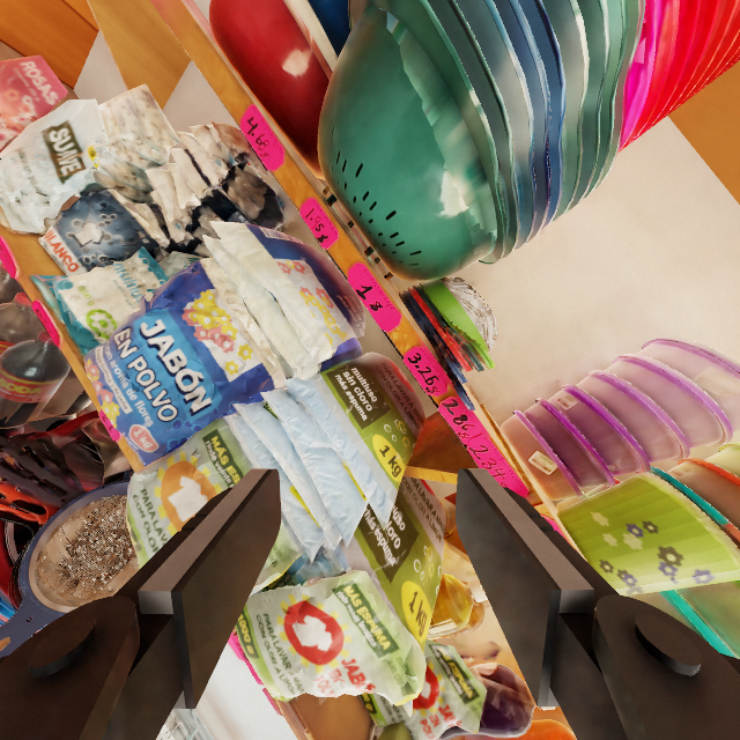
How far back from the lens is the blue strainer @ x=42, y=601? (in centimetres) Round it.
Its depth is about 26 cm.
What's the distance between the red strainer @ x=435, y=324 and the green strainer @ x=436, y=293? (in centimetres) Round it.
They're about 5 cm apart.
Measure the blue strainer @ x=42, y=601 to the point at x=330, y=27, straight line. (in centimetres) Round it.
Close to 67 cm.
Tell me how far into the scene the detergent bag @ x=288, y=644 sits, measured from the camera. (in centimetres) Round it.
About 25 cm.
